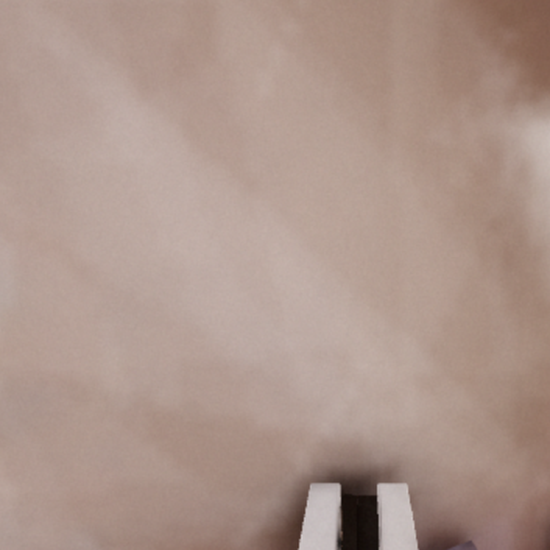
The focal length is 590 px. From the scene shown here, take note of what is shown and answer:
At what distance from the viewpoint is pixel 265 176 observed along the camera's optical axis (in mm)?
67

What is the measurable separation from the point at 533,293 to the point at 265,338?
4.1 cm

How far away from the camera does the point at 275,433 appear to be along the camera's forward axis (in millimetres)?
83

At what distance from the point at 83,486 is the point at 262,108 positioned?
0.167 feet

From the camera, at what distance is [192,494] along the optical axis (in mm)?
83

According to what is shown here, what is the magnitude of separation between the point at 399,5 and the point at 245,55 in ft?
0.059

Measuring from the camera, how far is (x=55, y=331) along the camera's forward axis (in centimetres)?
6.9

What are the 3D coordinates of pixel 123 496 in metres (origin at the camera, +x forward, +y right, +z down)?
(0.081, -0.018, 0.028)

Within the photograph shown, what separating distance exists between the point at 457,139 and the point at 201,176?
0.104 ft

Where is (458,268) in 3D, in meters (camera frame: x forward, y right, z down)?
(0.079, 0.025, -0.001)

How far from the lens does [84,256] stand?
66 millimetres

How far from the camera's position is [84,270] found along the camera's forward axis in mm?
67

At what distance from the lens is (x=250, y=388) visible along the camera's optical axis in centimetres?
7.9

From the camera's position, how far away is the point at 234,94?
62 mm

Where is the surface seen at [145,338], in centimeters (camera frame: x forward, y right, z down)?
(7.2, -1.5, 0.7)

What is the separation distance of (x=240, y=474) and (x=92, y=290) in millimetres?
34

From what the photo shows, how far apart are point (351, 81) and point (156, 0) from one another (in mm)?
22

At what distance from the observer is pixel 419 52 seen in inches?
2.55
